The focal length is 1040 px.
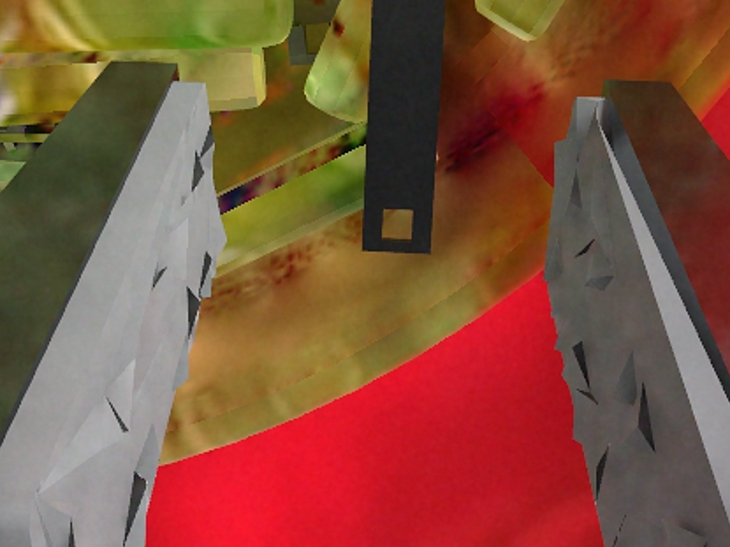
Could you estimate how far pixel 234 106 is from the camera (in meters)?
0.126

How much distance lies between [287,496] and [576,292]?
0.101 meters

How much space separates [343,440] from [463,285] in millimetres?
47

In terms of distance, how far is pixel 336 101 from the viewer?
122 millimetres

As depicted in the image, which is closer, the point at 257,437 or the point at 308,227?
the point at 308,227

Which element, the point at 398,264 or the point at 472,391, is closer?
the point at 398,264

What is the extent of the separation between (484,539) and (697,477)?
0.401 feet

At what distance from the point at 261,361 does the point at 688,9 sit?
0.060 metres

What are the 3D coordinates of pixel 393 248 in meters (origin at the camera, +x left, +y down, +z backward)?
(-0.003, -0.003, -0.113)

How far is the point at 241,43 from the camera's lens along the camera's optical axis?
11.5 centimetres

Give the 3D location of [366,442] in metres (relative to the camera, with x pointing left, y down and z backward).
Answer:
(0.000, 0.025, -0.152)

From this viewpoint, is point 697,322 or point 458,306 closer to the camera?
point 697,322

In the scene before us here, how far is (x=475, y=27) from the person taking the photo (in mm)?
127

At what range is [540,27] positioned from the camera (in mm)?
116

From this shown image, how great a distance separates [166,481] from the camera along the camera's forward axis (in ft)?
0.508

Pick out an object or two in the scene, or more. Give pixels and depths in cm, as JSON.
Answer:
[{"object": "strip", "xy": [412, 23], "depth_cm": 10.7}]

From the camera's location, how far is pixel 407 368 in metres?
0.148

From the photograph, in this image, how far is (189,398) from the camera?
0.121 metres
